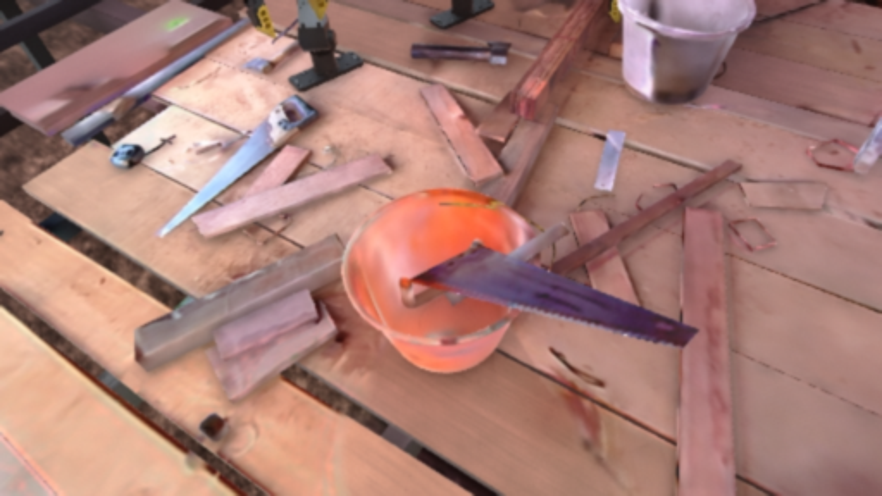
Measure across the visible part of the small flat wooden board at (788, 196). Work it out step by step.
Physical size ~ 15.3 cm
Opposite edges: (744, 196), (825, 196)
Size in pixels = 825 - 744 = 81 px
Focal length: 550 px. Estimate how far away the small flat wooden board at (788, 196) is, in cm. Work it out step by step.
Depth = focal length * physical size / size in pixels = 550 * 15.3 / 81 = 103.9 cm
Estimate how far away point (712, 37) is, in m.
1.12
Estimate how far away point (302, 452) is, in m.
0.83
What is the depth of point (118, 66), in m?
1.61
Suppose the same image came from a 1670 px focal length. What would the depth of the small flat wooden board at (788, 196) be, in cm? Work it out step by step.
Depth = focal length * physical size / size in pixels = 1670 * 15.3 / 81 = 315.4 cm
